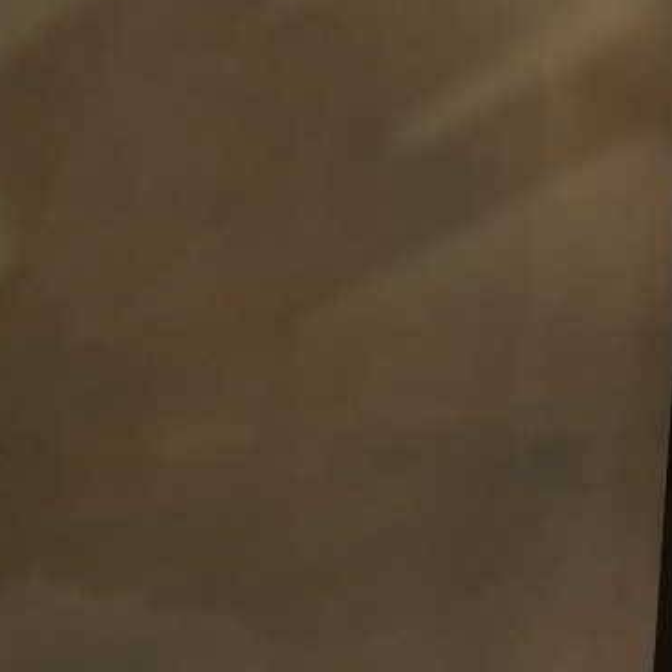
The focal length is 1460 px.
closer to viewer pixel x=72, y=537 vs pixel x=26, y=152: pixel x=26, y=152
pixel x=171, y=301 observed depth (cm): 13.9
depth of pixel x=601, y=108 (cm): 13.9
